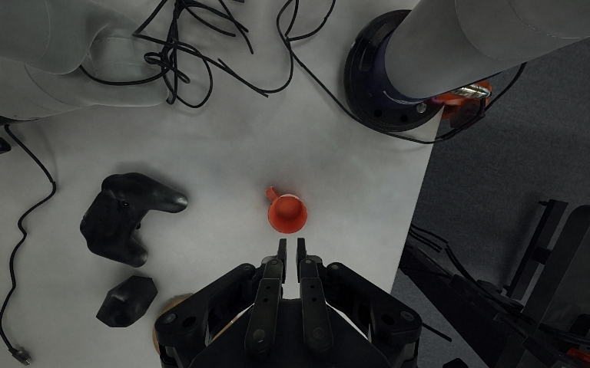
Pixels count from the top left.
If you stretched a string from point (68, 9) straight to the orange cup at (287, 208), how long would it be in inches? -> 12.1
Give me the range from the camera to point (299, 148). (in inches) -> 11.8
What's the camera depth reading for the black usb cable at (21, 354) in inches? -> 14.0
